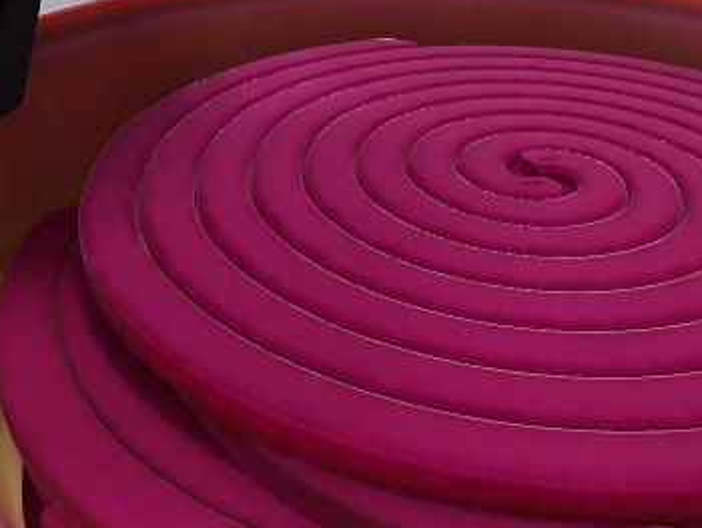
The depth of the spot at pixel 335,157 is 4.8 in.
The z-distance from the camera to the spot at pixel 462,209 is 4.3 in.
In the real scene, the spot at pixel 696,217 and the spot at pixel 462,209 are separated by 1.2 in, point to point.
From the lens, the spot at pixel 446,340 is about 3.3 in away.
